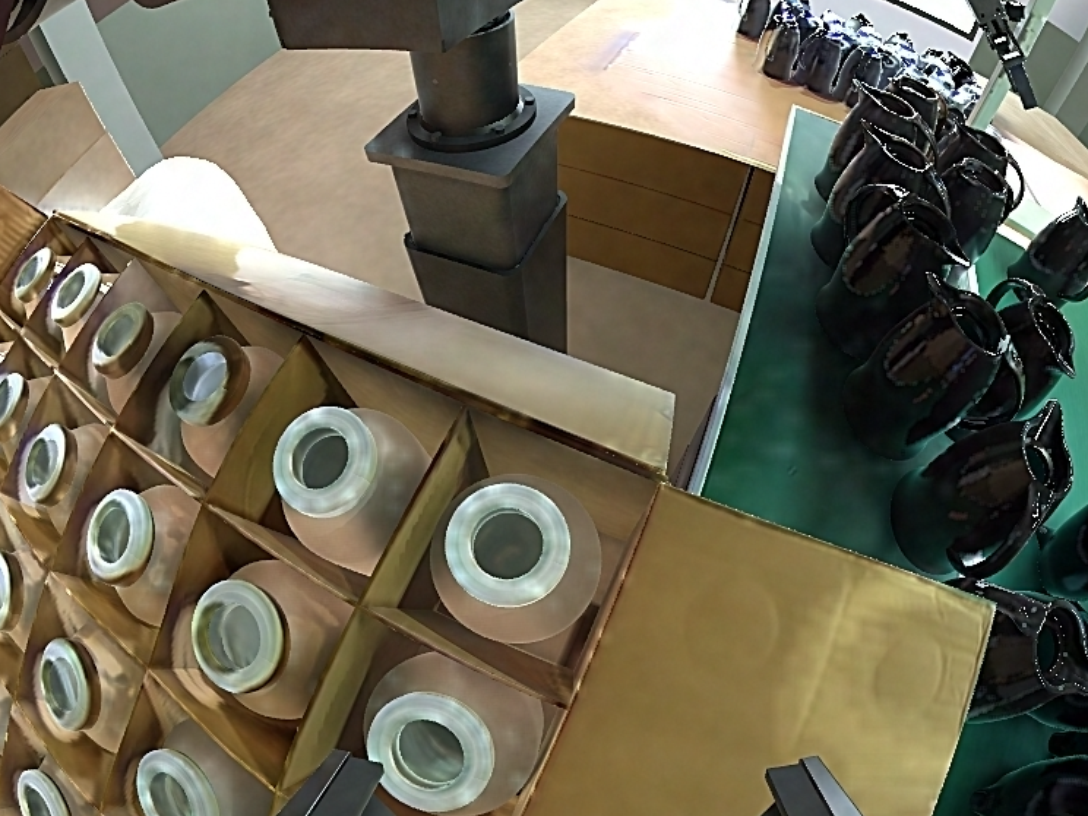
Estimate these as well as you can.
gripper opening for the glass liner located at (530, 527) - 90 millimeters
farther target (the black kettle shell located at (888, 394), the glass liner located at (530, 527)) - the black kettle shell
